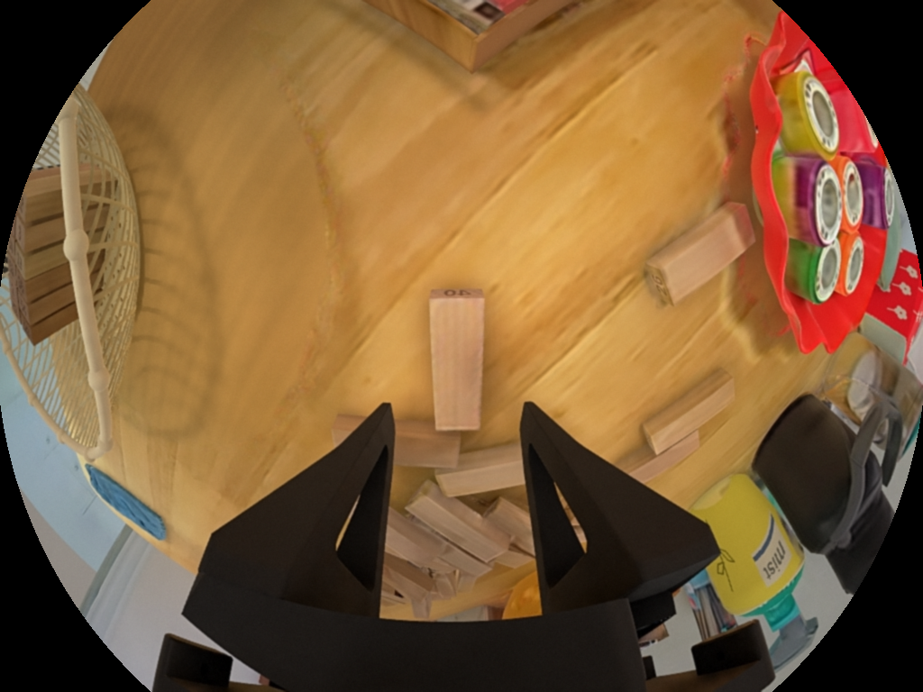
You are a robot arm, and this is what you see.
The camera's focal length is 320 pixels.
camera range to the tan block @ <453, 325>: 13 cm
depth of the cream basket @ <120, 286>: 8 cm
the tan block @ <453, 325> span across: 2 cm
